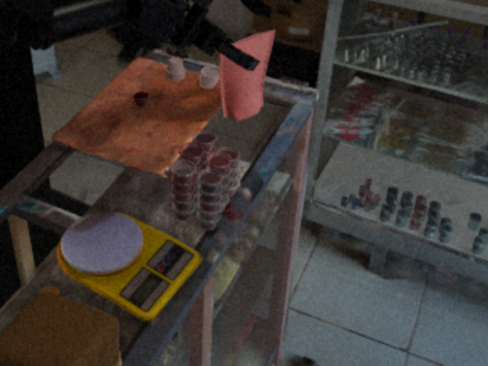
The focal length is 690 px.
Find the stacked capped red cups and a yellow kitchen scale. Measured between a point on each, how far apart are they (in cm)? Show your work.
Stacked capped red cups: at (186, 201), depth ~ 125.9 cm
Yellow kitchen scale: at (136, 266), depth ~ 116.2 cm
Gap across the image ~ 13.1 cm
Depth gap = 125.9 - 116.2 = 9.7 cm
Straight-line distance = sqrt(gap across the image**2 + depth gap**2) = sqrt(13.1**2 + 9.7**2) = 16.3 cm
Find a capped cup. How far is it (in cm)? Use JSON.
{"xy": [223, 162], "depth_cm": 123.9}
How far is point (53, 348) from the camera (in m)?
0.911
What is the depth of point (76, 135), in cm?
149.4
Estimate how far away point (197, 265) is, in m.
1.181
